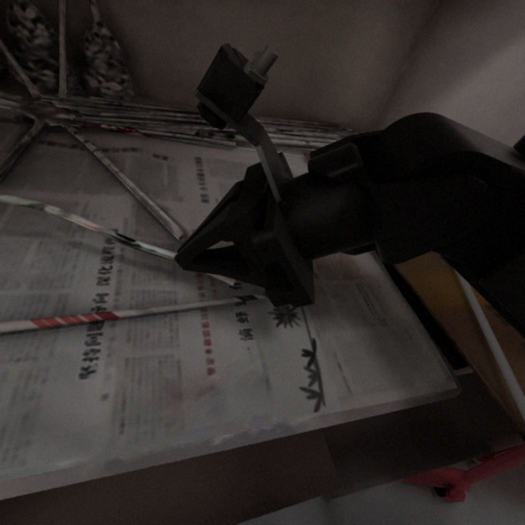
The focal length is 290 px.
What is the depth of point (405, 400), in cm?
23.4
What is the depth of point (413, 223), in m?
0.149
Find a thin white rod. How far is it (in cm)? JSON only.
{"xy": [519, 394], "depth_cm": 21.8}
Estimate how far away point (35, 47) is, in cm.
37.1
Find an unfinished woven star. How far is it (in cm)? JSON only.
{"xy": [44, 109], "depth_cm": 35.2}
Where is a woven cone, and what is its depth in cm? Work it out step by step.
Position in the image: (100, 63)
Opposite edges: (82, 60), (119, 47)
Apparent size = sqrt((119 - 82)^2 + (60 - 47)^2) = 39 px
Real size: about 5.6 cm
Depth = focal length * real size / apparent size = 290 * 5.6 / 39 = 41.6 cm
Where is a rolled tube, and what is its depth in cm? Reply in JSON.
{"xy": [89, 121], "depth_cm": 37.5}
